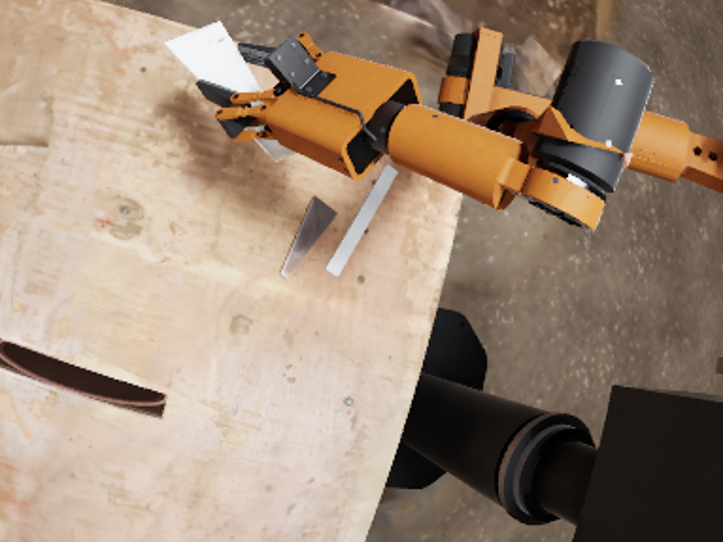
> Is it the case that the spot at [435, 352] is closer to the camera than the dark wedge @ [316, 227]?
no
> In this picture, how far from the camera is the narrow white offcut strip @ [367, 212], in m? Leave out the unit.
0.766
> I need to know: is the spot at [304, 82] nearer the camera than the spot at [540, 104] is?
yes
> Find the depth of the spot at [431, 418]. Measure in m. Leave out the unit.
0.894
